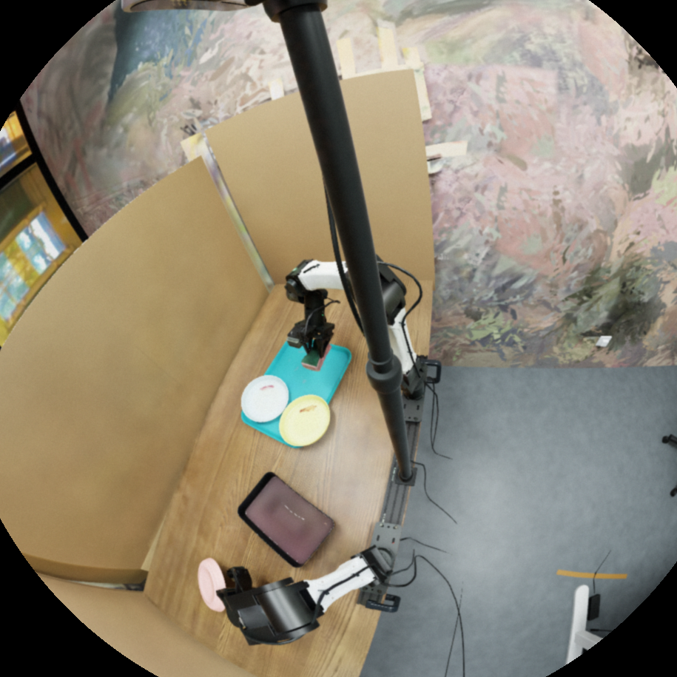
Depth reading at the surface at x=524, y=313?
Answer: About 1156 mm.
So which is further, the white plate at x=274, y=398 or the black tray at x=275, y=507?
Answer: The white plate.
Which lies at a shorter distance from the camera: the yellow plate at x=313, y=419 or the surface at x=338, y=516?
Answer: The surface at x=338, y=516.
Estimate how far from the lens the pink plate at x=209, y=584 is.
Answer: About 521 mm.
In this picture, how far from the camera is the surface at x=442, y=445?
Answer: About 1374 mm.
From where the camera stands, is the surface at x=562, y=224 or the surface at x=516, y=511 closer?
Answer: The surface at x=562, y=224.
